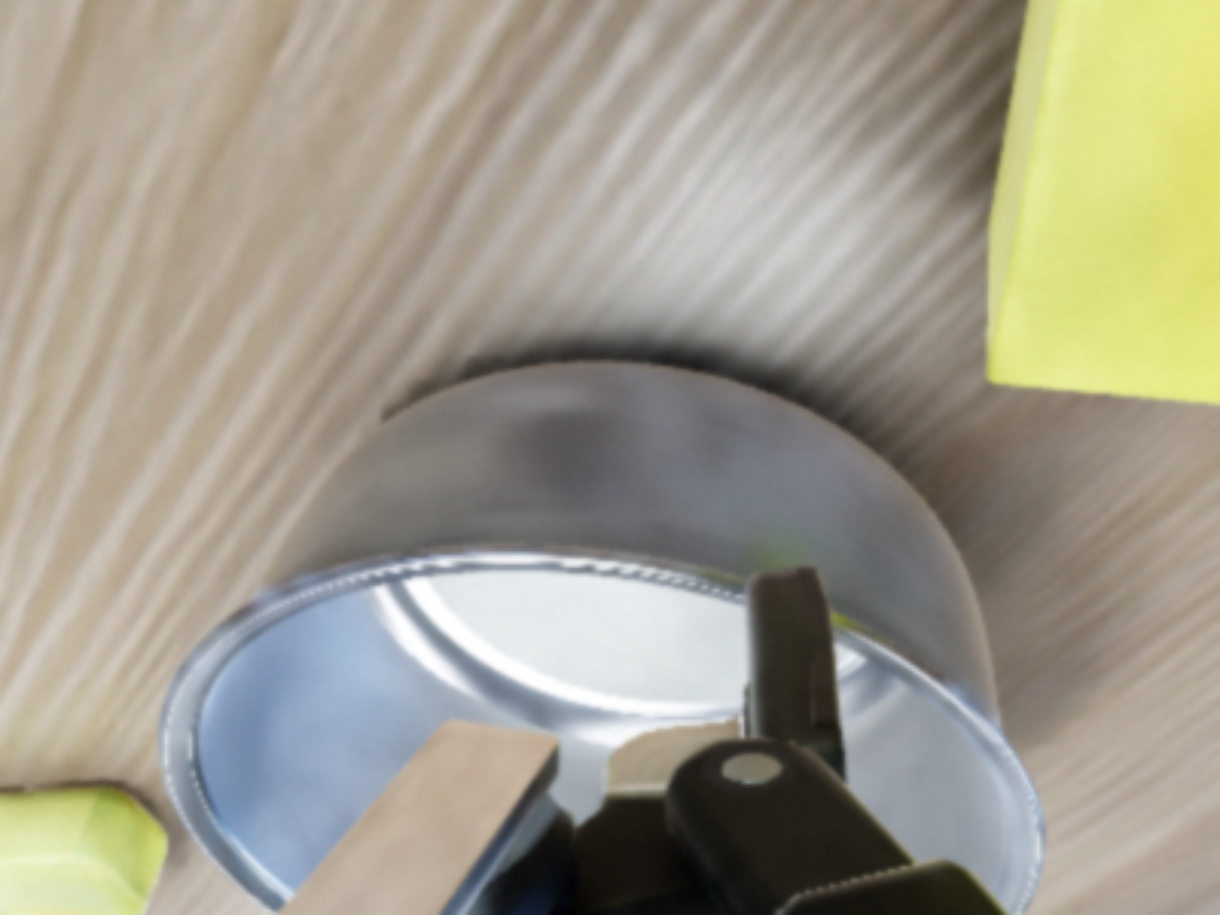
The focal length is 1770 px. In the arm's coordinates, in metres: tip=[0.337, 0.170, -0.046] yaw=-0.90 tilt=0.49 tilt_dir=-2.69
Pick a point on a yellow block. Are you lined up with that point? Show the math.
Yellow block: pixel (1166, 86)
Going straight down, the gripper lands at: (1069, 389)
Error right in the picture: about 0.005 m
Error up in the picture: about 0.041 m
Picture right, in the arm's axes = (cos(yaw), sin(yaw)) = (cos(-0.90), sin(-0.90)) = (0.622, -0.783)
Picture up, in the arm's axes = (-sin(yaw), cos(yaw)) = (0.783, 0.622)
Move = error right * picture right + error up * picture up = 0.005 * (0.622, -0.783) + 0.041 * (0.783, 0.622) = (0.035, 0.022) m
New position = tip + move = (0.337, 0.170) + (0.035, 0.022) = (0.372, 0.192) m
Length of the move = sqrt(0.035^2 + 0.022^2) = 0.041 m
Lined up (within 0.02 m)? 0.041 >= 0.02, so no
